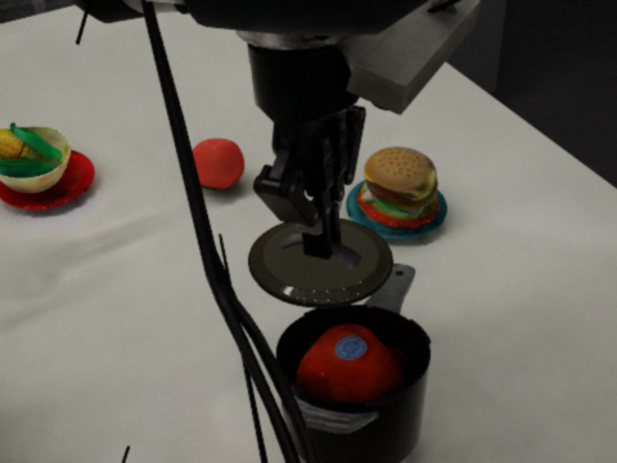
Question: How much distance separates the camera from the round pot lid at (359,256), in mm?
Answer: 771 millimeters

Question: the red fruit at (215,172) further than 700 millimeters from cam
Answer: Yes

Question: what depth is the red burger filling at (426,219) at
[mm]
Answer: 967 millimeters

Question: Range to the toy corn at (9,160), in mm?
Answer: 989 millimeters

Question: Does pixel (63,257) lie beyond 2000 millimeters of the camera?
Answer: No

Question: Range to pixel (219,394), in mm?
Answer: 825 millimeters

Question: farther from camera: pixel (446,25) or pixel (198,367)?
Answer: Pixel (198,367)

